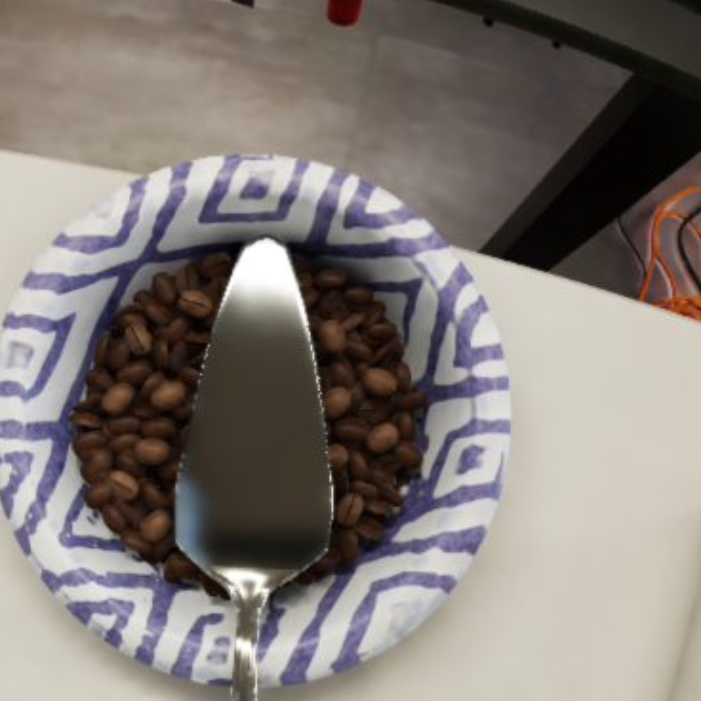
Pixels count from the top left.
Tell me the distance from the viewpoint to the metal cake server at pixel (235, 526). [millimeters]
Estimated at 204 millimeters.
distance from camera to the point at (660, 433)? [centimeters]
About 25.2 centimeters from the camera.
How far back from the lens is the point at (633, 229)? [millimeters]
1210 millimeters, roughly.
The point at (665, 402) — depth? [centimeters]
Roughly 25.4 centimeters from the viewpoint.
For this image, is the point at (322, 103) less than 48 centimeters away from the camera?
nope
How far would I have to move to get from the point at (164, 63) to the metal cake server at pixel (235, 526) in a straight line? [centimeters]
Around 114.1 centimeters, point to point.
